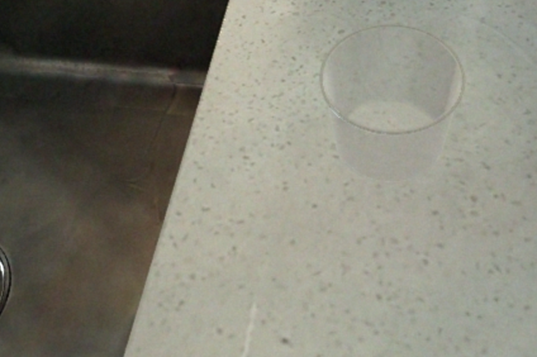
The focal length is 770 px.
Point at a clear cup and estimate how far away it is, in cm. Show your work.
Position in the image: (383, 95)
Edge pixels: (356, 174), (412, 26)
Span in the image = √((412 - 356)² + (174 - 26)²) = 158 px
Physical span ≈ 9.0 cm
Depth = focal length · physical span / span in the image = 770 · 9.0 / 158 = 43.9 cm
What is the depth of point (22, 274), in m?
0.668
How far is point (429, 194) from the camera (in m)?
0.434
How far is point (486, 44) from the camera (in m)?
0.501
